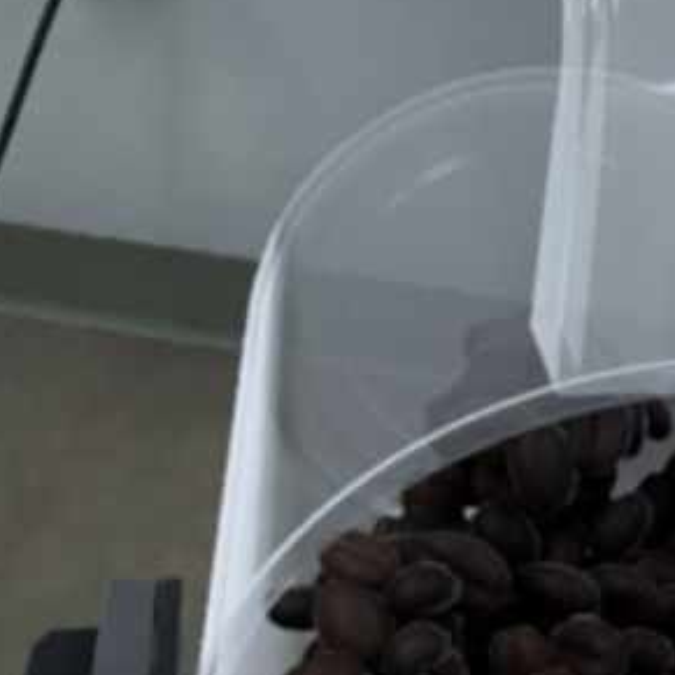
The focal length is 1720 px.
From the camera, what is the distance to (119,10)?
126.1 cm

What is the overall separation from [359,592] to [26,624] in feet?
3.711

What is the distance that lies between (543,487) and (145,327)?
51.38 inches

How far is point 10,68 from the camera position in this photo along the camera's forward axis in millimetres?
1321

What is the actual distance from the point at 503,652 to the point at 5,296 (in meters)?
1.355

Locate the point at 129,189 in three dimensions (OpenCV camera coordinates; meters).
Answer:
(-0.168, -0.119, 1.384)

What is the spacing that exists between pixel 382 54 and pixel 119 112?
0.722 ft

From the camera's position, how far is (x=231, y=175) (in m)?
1.351

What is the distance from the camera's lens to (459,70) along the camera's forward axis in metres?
1.238

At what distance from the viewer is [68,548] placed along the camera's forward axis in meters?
1.320

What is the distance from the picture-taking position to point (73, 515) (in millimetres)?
1343

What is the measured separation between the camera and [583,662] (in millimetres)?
176

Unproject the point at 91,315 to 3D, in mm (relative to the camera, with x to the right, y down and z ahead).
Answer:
(-214, -19, 1490)

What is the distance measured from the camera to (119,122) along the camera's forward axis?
1.336m

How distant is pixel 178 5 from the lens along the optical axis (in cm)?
124.8

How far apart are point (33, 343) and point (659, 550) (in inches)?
51.42

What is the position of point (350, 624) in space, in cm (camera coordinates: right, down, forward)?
(0.1, 3.0, 17.7)

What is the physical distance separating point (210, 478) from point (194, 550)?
74mm
